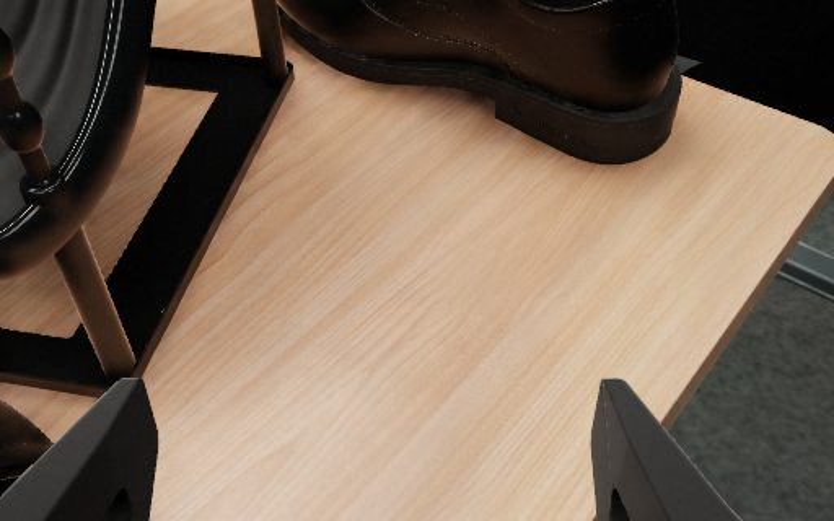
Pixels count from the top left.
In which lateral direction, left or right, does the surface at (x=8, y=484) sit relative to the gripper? Left, that's it.
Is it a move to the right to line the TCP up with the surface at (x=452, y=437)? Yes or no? Yes
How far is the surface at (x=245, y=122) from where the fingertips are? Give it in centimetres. Something like 44.3 cm.
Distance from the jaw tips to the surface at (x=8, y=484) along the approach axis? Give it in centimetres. The surface at (x=8, y=484): 13.9 cm.
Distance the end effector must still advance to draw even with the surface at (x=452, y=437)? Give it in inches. 6.5 in more.
